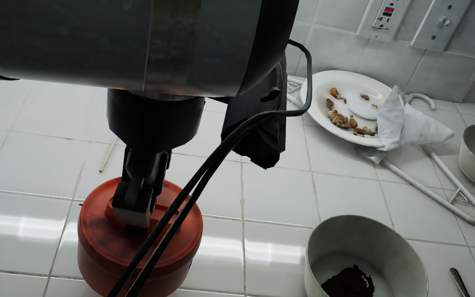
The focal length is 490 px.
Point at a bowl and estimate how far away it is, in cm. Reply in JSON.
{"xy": [376, 242], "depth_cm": 62.6}
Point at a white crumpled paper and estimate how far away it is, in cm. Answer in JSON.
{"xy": [392, 132], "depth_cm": 79.9}
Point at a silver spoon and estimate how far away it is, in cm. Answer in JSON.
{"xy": [462, 286], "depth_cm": 64.8}
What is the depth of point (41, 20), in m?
0.194
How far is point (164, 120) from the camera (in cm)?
36.1
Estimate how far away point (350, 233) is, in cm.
62.9
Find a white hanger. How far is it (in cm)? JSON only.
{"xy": [417, 184], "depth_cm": 77.8}
